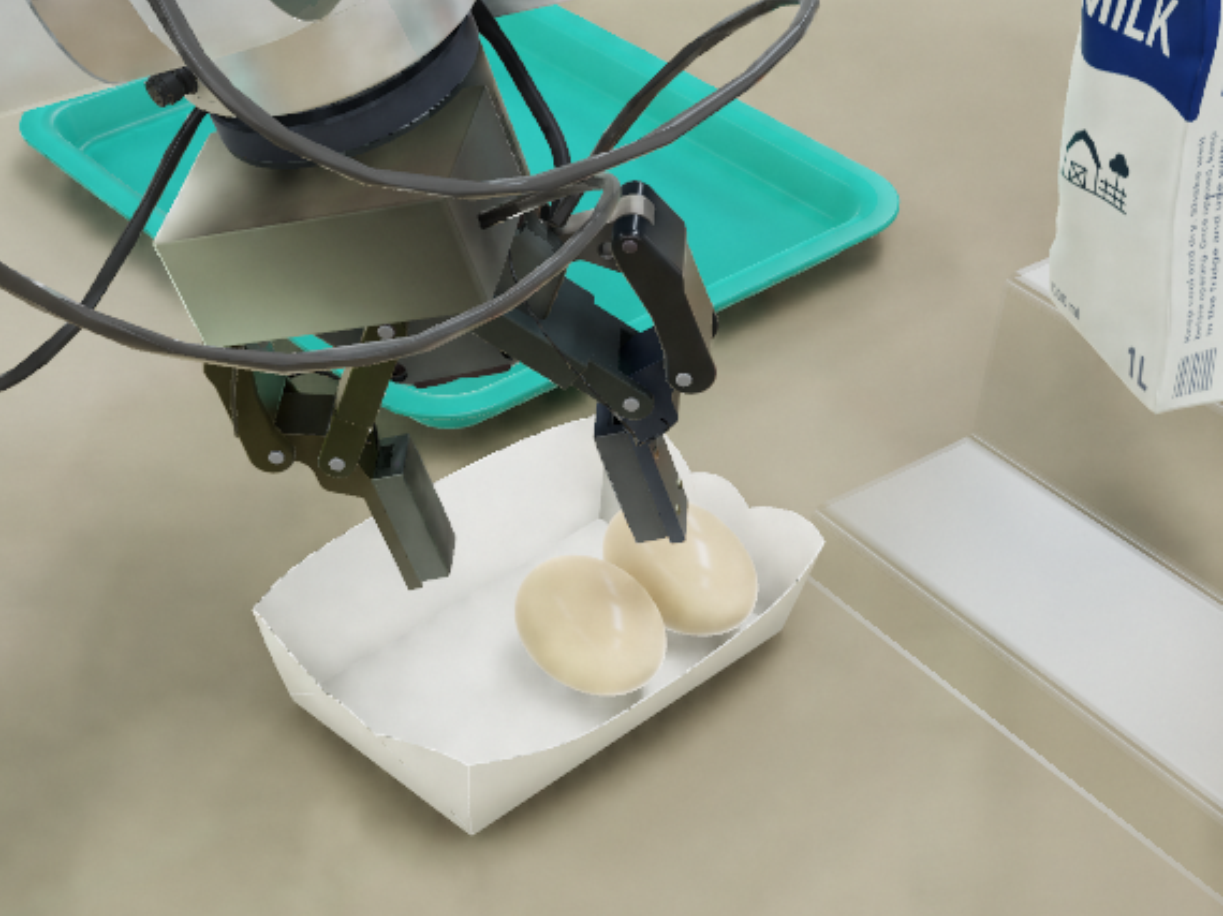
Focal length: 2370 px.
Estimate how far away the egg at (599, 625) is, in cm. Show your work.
True span ≈ 5.0 cm
Edges: (514, 625), (662, 625)
Apparent span = 662 - 514 = 148 px
Depth = focal length · true span / apparent span = 2370 · 5.0 / 148 = 80.1 cm
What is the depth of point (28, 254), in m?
1.02
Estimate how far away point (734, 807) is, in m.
0.74
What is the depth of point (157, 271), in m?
1.01
